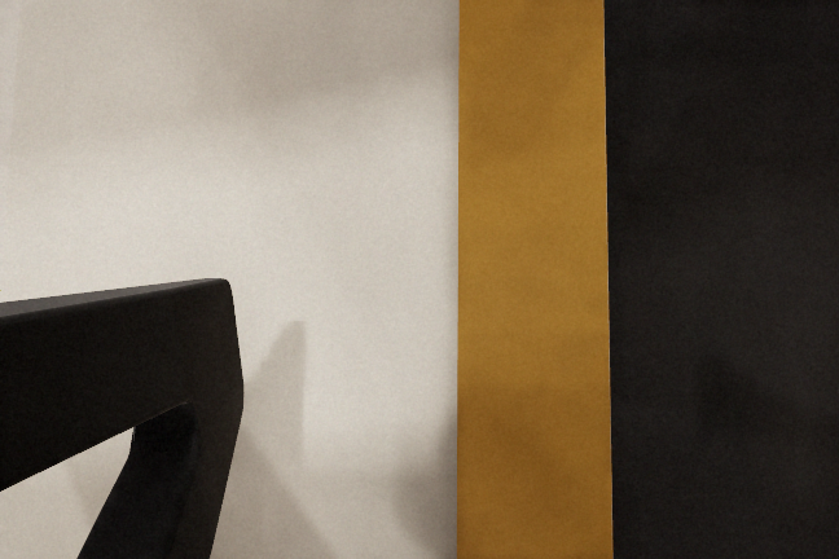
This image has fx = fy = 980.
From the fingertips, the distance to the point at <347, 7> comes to 2 inches.
